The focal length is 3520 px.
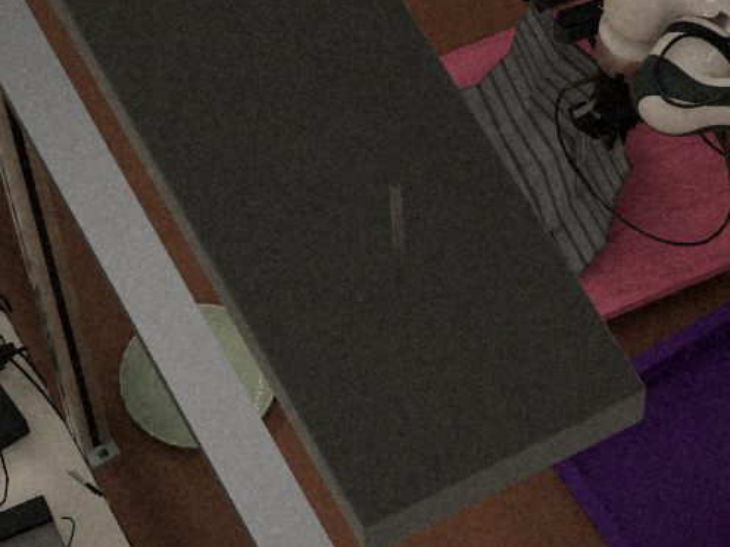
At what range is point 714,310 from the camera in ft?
14.337

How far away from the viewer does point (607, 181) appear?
4.255m

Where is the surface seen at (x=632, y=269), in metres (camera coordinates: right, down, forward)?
(0.332, -0.005, 4.374)

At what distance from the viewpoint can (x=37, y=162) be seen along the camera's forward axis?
12.258ft

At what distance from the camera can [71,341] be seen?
4.111 metres

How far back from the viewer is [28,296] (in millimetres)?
4486

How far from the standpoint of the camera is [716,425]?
4.361m

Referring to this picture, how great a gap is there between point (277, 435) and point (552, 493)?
35.0 centimetres

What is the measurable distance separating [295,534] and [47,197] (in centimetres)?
89.3

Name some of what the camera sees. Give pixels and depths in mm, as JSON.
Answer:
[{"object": "black cables", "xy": [5, 353], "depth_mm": 4407}]

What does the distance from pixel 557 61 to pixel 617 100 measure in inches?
11.05

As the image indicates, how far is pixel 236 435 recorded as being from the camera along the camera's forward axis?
3.063m

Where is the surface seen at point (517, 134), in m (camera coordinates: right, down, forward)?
(0.192, -0.176, 4.445)

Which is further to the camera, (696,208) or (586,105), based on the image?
(696,208)

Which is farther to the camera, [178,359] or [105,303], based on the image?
[105,303]

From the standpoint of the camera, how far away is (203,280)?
4487mm

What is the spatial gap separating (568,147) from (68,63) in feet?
2.299

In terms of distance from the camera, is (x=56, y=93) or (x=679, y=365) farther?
(x=679, y=365)
